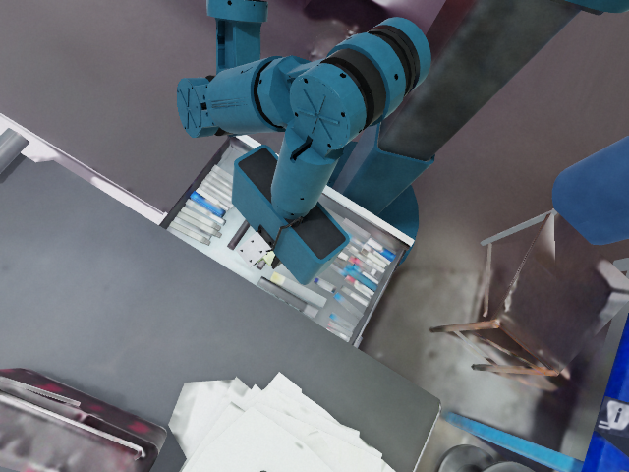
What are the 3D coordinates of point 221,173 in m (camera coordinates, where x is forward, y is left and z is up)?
(1.051, 0.251, 0.169)

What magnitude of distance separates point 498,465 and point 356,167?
108.0cm

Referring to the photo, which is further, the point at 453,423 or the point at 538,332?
the point at 453,423

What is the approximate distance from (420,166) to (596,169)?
126.0 centimetres

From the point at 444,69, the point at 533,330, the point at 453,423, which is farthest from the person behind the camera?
the point at 453,423

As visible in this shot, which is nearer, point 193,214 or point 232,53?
point 232,53

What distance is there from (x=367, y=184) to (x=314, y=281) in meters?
0.290

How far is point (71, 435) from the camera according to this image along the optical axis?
40.7 centimetres

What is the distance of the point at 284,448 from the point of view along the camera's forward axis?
494 millimetres

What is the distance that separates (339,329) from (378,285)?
163 mm

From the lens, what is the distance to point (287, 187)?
0.335m

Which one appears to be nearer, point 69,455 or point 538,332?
point 69,455

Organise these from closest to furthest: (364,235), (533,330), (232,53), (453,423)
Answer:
(232,53), (364,235), (533,330), (453,423)

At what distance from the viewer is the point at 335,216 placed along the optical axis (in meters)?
1.096

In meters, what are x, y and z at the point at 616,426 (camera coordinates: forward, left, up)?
(0.822, -0.640, -0.403)

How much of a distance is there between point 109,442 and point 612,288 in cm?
155.8

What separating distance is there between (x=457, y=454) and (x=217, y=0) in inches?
65.27

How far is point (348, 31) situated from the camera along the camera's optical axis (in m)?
1.846

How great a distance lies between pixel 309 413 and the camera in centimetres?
52.2

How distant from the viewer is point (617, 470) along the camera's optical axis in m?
0.851

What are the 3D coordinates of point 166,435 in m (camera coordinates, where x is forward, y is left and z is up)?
(0.494, 0.188, -0.253)

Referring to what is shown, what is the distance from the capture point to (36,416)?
1.331 feet

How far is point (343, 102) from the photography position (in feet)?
0.805
